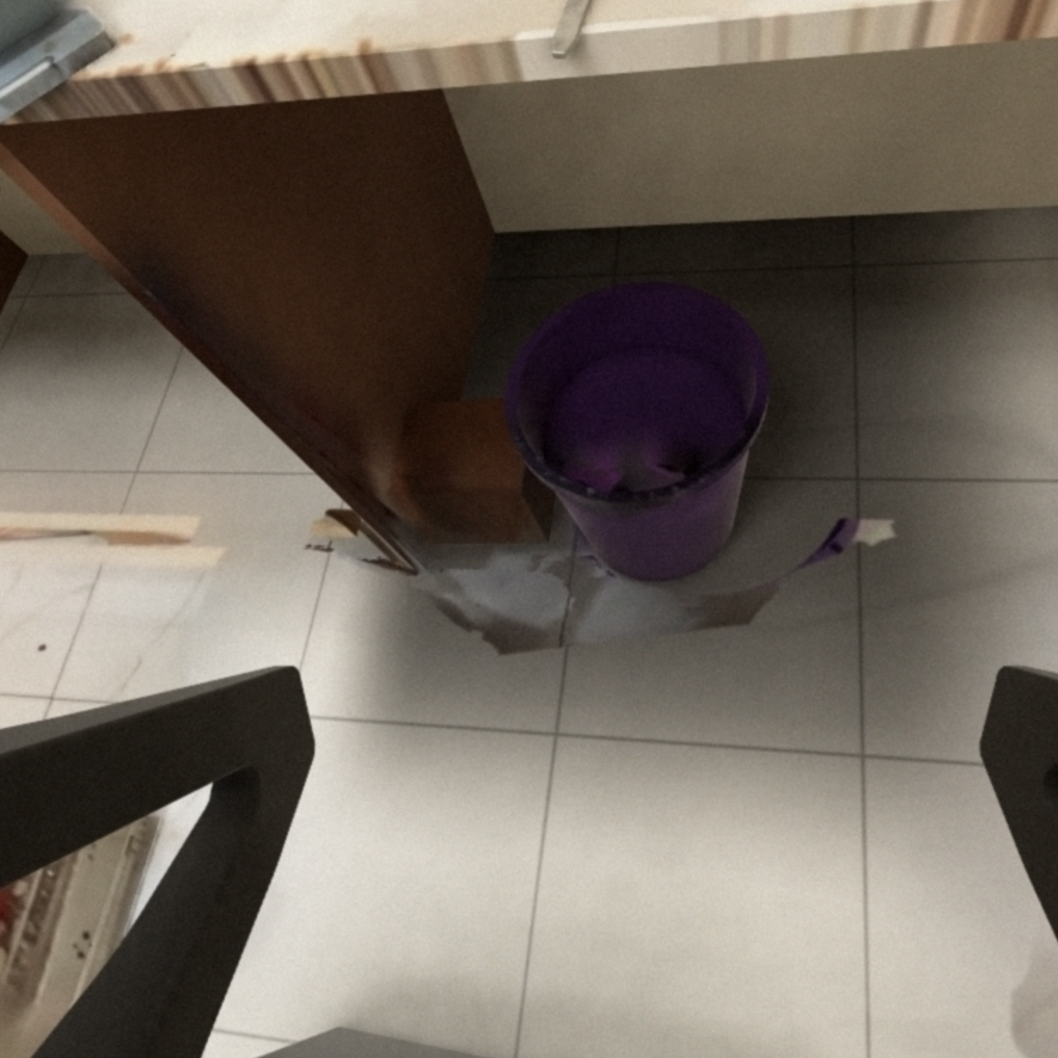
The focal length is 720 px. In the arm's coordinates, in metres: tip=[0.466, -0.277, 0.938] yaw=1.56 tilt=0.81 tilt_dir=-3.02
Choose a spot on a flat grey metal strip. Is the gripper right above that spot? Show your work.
Flat grey metal strip: at (578, 0)
Where the gripper would land: (723, 859)
Gap right in the picture ≈ -0.044 m
Gap up in the picture ≈ 0.384 m
Picture right, in the arm's axes = (cos(yaw), sin(yaw)) = (cos(1.56), sin(1.56)) = (0.011, 1.000)
Picture up, in the arm's axes = (-sin(yaw), cos(yaw)) = (-1.000, 0.011)
Move = gap right × picture right + gap up × picture up = -0.044 × (0.011, 1.000) + 0.384 × (-1.000, 0.011) = (-0.384, -0.040) m
Goal = tip + move = (0.466, -0.277) + (-0.384, -0.040) = (0.082, -0.317) m
Length of the move = √((-0.384)² + (-0.040)²) = 0.386 m
Lined up (within 0.02 m)? 0.386 ≥ 0.02, so no
